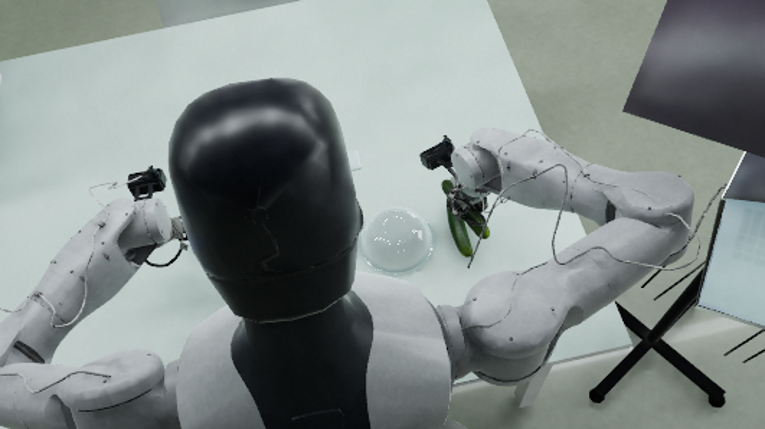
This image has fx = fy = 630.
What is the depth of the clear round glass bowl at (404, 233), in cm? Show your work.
Real span ≈ 15.6 cm
Opposite edges: (371, 266), (421, 216)
Span in the image = √((421 - 371)² + (266 - 216)²) = 71 px
Depth = focal length × real span / span in the image = 630 × 15.6 / 71 = 138.4 cm
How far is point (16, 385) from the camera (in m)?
0.820
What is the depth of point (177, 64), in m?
1.760
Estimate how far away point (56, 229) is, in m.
1.521
